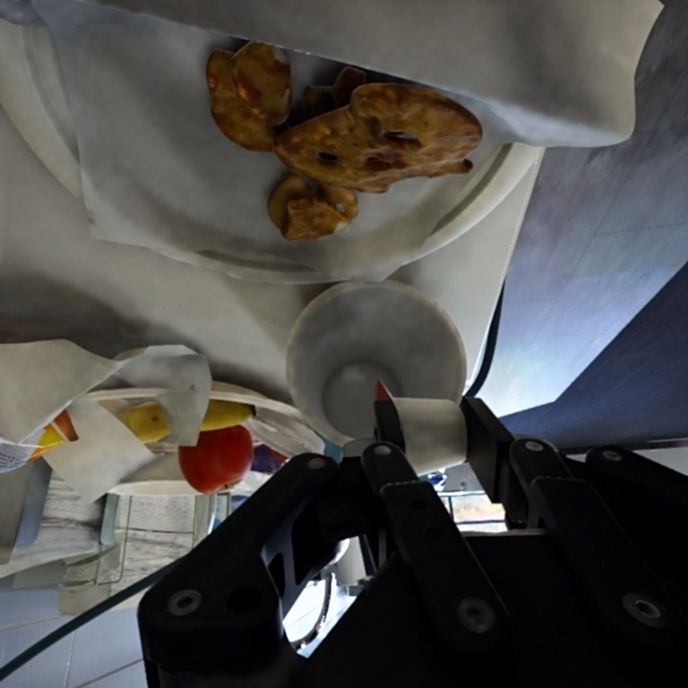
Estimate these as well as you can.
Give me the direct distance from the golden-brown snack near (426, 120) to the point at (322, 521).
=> roughly 10.2 cm
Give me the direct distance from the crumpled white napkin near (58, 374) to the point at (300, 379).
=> roughly 11.6 cm
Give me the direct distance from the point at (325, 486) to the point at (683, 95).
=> roughly 148.1 cm
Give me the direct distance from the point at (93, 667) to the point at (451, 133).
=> roughly 93.2 cm
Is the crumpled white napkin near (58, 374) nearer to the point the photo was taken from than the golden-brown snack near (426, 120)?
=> no
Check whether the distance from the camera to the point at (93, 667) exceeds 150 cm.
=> no
